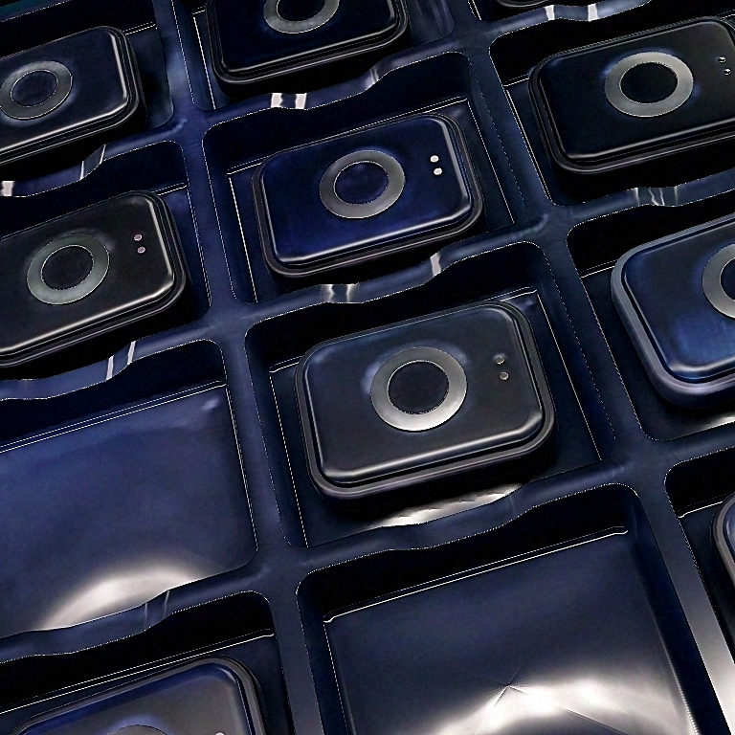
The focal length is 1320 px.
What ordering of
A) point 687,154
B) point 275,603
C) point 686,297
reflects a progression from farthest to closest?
point 687,154 > point 686,297 > point 275,603

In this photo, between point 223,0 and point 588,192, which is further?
point 223,0

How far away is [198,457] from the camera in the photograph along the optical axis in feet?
0.934

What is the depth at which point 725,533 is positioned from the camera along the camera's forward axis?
0.793 feet

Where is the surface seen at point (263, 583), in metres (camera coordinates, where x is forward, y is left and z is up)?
(0.251, 0.020, -0.041)

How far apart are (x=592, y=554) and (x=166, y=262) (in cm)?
11.7

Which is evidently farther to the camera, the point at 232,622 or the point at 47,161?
the point at 47,161

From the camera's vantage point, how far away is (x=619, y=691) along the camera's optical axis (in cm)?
24.0

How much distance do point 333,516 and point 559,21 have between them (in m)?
0.132

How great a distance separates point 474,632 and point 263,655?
4.2 centimetres

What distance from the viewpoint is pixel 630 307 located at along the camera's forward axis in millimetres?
272

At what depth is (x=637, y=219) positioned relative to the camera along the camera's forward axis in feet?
0.932

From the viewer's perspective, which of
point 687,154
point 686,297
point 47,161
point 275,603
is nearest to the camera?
point 275,603

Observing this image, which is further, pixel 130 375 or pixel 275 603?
pixel 130 375

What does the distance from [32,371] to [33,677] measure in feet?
0.237

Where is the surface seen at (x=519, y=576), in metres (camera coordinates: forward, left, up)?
(0.257, -0.030, -0.041)

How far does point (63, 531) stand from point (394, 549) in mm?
75

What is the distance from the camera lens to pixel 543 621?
0.250 meters

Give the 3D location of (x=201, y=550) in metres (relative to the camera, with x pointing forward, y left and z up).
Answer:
(0.273, 0.034, -0.038)

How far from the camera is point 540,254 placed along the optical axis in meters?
0.281

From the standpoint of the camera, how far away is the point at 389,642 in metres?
0.254

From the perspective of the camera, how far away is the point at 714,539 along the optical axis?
24.3 centimetres

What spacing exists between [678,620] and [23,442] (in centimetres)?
14.8
